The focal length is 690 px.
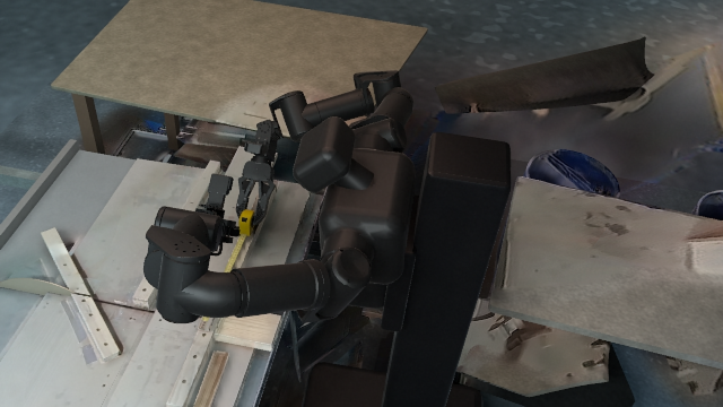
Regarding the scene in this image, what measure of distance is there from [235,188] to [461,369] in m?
1.035

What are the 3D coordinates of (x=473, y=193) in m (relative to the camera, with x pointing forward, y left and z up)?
(1.325, -0.215, 0.018)

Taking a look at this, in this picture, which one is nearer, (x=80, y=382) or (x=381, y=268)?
(x=381, y=268)

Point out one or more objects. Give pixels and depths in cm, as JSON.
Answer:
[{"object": "brown wooden strip", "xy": [215, 371], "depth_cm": 158.6}, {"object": "yellow tape measure", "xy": [246, 222], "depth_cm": 184.3}]

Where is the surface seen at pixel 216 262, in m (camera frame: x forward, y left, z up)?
(1.829, 0.383, -0.157)

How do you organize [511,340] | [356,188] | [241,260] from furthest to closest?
[511,340], [241,260], [356,188]

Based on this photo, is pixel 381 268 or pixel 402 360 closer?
pixel 381 268

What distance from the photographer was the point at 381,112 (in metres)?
1.685

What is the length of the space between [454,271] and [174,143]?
7.802 ft

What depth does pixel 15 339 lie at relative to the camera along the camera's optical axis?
162.9 cm

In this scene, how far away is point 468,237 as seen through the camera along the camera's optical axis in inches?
55.30

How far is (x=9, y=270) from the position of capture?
1.801 metres

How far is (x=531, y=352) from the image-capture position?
250.6 cm

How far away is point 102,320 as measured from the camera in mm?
1669

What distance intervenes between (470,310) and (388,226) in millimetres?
338

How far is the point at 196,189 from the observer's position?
200.3 cm

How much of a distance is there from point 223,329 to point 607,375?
1406 mm

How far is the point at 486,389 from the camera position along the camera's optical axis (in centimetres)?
248.7
